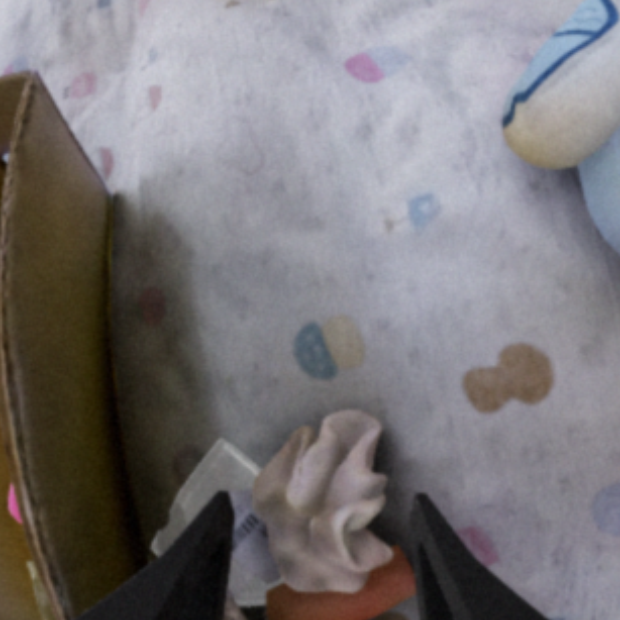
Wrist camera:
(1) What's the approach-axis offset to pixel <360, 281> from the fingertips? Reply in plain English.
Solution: Close to 5.0 cm.
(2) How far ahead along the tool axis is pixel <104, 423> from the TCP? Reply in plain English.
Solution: Roughly 2.2 cm ahead of the tips.
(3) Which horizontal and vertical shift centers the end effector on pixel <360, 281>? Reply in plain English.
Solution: It needs 1.3 cm to the right and 5.4 cm up.
